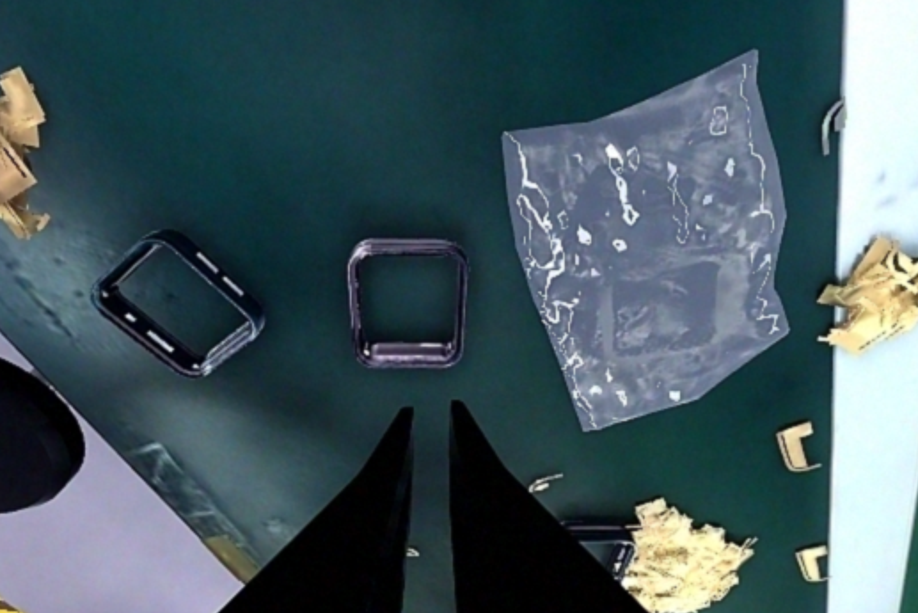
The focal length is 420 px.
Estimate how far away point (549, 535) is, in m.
0.056
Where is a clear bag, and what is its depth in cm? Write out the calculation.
Position in the image: (691, 166)
Edges: (529, 289), (784, 204)
Span in pixels = sqrt((784 - 529)^2 + (289 - 204)^2) = 269 px
True span: about 9.0 cm
Depth = focal length * true span / span in pixels = 420 * 9.0 / 269 = 14.1 cm
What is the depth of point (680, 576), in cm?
21.9
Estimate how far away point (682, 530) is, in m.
0.212
